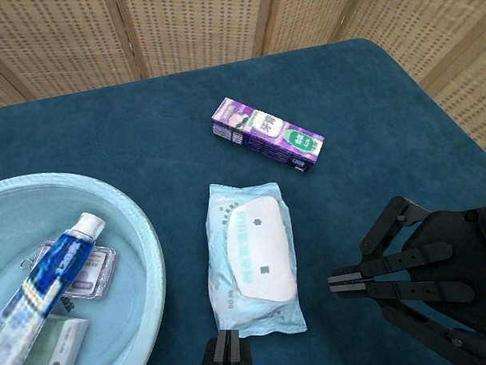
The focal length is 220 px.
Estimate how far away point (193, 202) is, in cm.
33.8
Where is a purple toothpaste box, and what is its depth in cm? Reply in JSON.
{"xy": [288, 143], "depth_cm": 34.9}
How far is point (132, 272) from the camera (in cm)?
28.6
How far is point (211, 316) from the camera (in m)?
0.28
